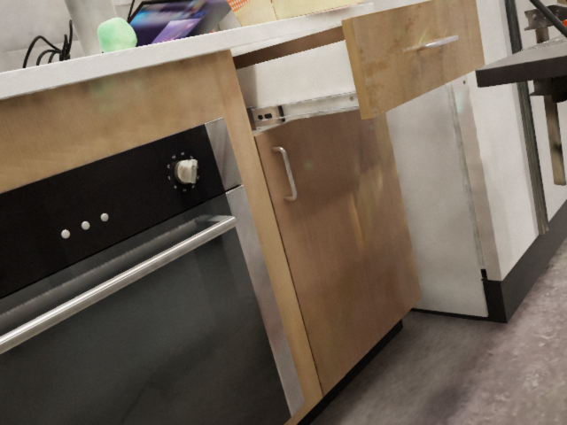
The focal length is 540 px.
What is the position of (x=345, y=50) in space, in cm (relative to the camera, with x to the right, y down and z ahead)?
(9.9, -25.5, 84.8)

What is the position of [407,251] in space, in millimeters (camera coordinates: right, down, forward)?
(327, 101, 1412)

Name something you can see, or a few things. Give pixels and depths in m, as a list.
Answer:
- oven knob [183,169]: 0.839 m
- open drawer [411,35]: 0.911 m
- drawer runner [274,113]: 0.987 m
- white panel [508,225]: 1.415 m
- cupboard door [374,282]: 1.299 m

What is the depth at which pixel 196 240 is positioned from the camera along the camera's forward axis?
813 millimetres

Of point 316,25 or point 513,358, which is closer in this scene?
point 316,25

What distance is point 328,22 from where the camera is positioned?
3.692 ft

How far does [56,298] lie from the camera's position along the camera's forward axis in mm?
706

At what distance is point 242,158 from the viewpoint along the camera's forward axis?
98.2cm

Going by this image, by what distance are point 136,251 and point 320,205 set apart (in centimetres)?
46.7

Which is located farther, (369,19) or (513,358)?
(513,358)

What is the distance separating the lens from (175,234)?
0.843m

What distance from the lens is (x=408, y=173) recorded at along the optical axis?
144.3cm

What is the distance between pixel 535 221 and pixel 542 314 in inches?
11.12

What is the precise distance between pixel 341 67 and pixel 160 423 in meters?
0.626

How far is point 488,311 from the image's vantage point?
145.7 centimetres

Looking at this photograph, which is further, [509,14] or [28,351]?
[509,14]

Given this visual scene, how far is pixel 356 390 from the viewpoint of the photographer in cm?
132.8

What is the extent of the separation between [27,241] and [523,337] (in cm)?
118.9
